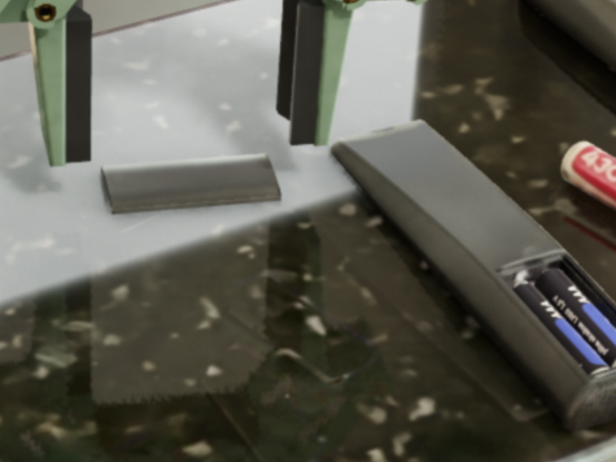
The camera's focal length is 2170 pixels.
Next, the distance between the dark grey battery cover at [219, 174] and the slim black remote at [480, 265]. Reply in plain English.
Around 9.7 cm, point to point.
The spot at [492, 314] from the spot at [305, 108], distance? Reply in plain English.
Around 9.0 cm, point to point.
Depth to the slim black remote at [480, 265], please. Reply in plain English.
Roughly 63.2 cm from the viewpoint.
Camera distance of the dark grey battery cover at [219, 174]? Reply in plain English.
Depth: 68.3 cm.
